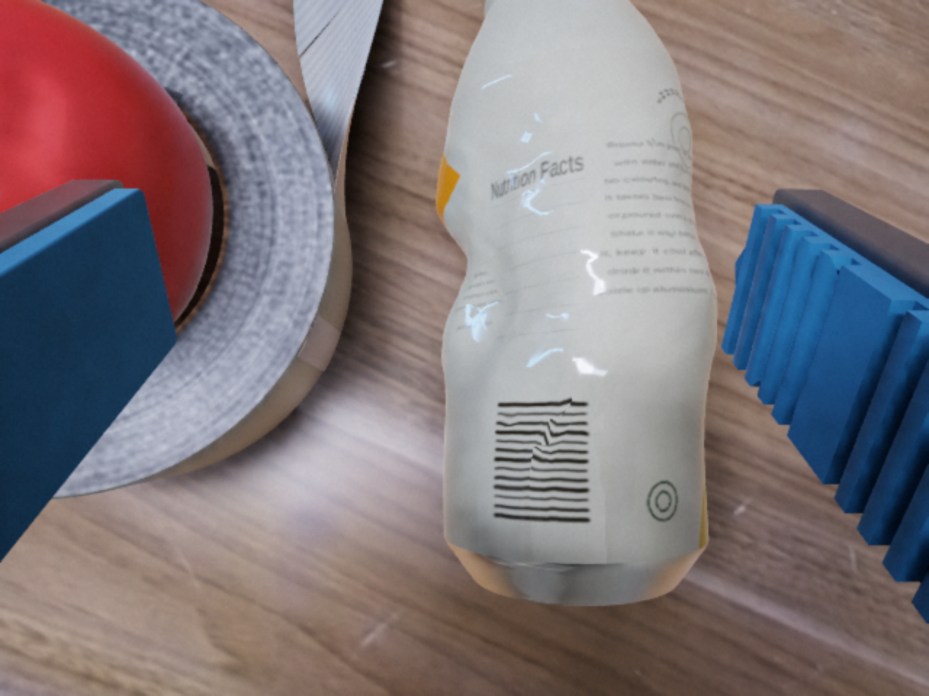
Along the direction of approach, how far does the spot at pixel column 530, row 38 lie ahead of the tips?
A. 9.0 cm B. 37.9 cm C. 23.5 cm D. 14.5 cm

A. 9.0 cm

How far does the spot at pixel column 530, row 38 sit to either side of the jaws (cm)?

1.8 cm right

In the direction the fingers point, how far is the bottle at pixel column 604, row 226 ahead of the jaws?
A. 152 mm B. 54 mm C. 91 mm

B. 54 mm

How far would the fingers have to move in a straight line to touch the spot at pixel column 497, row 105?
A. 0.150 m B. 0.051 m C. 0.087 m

C. 0.087 m

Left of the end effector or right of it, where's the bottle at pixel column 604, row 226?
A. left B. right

B. right

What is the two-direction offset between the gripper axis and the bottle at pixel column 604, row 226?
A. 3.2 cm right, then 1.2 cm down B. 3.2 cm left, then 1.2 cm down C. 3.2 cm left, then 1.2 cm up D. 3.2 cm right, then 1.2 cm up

A. 3.2 cm right, then 1.2 cm down

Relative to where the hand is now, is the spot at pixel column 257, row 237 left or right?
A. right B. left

B. left

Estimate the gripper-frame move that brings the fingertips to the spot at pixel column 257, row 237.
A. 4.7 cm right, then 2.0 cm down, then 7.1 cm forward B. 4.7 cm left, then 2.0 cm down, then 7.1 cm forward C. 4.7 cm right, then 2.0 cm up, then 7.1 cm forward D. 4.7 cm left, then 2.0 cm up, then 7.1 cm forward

B. 4.7 cm left, then 2.0 cm down, then 7.1 cm forward

